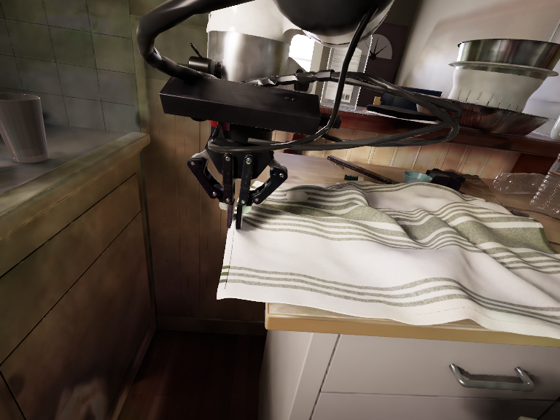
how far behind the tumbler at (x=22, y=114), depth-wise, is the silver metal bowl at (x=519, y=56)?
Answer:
16.2cm.
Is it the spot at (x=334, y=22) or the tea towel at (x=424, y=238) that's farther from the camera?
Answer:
The tea towel at (x=424, y=238).
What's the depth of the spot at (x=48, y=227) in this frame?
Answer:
53.1cm.
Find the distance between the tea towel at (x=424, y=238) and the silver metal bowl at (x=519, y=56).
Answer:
60.6cm.
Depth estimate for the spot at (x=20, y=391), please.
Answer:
50.2cm.
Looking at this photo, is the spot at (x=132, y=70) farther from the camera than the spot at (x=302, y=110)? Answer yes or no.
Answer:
Yes.
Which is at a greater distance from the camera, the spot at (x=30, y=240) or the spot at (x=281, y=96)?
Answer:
The spot at (x=30, y=240).
